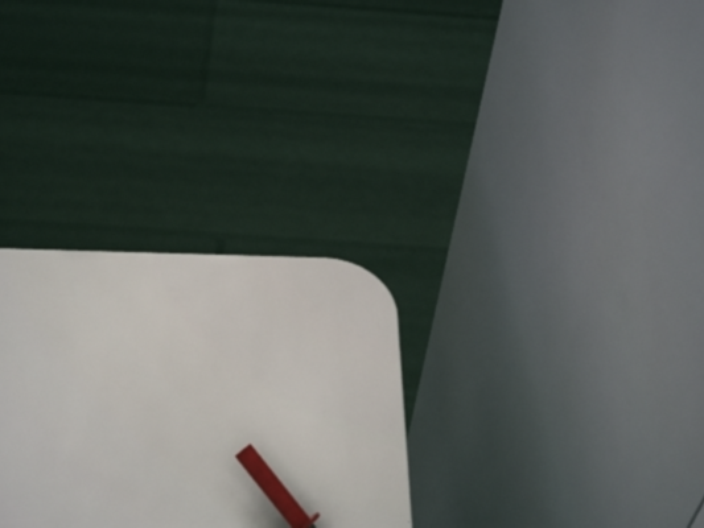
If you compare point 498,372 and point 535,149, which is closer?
point 535,149

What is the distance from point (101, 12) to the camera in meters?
2.155

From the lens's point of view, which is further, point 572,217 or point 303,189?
point 303,189

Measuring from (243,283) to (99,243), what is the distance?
1.023 m

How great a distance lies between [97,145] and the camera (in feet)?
6.476

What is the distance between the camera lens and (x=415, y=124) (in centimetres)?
205.5

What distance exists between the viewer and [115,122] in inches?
79.00

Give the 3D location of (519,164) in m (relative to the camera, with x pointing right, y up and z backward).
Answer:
(0.106, 0.063, -0.891)

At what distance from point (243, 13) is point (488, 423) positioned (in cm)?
130.8

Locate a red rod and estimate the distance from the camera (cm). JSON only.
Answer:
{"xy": [289, 502], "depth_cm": 75.3}

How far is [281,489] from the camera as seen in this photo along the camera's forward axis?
75.4 centimetres

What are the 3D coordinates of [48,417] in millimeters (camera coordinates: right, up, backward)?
(-171, -87, -798)

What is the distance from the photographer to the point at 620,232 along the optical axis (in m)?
0.712

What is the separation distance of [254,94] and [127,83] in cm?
18.5

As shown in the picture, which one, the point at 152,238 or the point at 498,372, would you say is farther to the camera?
the point at 152,238

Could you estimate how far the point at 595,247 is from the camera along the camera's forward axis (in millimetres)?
752

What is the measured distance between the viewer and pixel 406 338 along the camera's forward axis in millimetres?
1802

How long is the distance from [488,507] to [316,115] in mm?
1118
